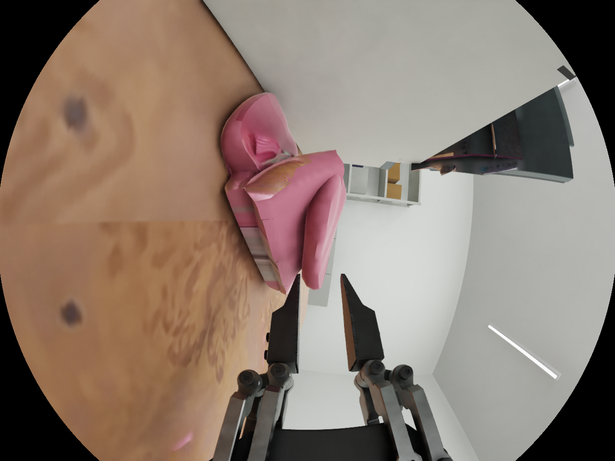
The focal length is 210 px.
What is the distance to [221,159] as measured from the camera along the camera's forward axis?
4.36 inches

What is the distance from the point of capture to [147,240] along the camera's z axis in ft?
0.210

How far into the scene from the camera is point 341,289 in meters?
0.126

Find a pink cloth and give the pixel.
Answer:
(282,221)

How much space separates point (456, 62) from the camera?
71mm

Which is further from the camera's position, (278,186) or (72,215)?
(278,186)

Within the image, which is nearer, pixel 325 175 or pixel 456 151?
pixel 325 175

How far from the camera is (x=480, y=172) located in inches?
8.97

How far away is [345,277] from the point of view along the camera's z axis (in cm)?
12.6

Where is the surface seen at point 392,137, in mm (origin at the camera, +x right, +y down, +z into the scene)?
(96, -105, 212)

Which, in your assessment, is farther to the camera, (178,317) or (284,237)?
(284,237)

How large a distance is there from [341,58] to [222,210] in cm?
11.6

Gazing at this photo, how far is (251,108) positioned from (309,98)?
0.237ft

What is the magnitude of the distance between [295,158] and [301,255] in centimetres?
7.8

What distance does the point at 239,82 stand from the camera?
0.357 feet

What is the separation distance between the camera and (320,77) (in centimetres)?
12.1

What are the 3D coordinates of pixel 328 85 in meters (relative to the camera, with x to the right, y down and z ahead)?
(0.015, -0.105, 0.130)

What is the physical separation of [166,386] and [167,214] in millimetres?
81
